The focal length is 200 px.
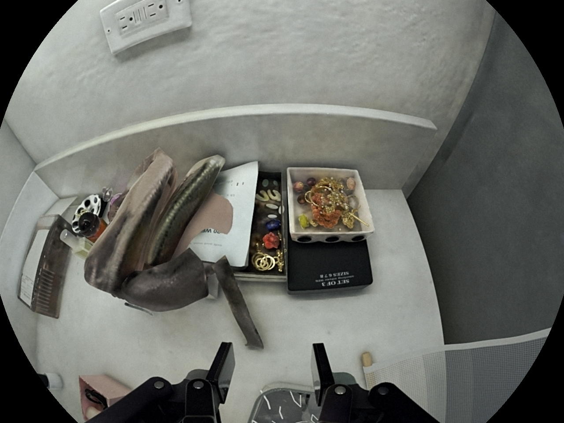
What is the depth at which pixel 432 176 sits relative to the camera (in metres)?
0.29

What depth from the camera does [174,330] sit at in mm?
220

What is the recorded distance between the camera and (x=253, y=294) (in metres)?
0.26

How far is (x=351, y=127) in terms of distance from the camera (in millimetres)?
240

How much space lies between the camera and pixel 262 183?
12.00 inches

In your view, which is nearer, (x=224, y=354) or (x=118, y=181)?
(x=224, y=354)

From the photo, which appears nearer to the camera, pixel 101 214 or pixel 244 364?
pixel 244 364

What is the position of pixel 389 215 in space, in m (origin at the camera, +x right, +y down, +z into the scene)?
(0.191, 0.007, 0.324)

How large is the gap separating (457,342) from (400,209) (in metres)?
0.26

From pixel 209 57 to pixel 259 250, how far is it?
24.2cm

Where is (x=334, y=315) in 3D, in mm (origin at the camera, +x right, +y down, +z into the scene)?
(69, 138, 238)

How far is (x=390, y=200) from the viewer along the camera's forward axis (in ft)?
1.12

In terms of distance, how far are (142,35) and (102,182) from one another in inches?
11.50

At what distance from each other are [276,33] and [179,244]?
261mm

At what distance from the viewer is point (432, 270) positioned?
0.948ft

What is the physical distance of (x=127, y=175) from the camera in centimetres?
28.2

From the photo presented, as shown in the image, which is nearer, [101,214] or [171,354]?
[171,354]

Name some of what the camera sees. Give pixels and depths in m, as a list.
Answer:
- gold hoop earrings (256, 265): 0.235 m
- grey bin (275, 386): 0.168 m
- brownish plastic box (59, 249): 0.225 m
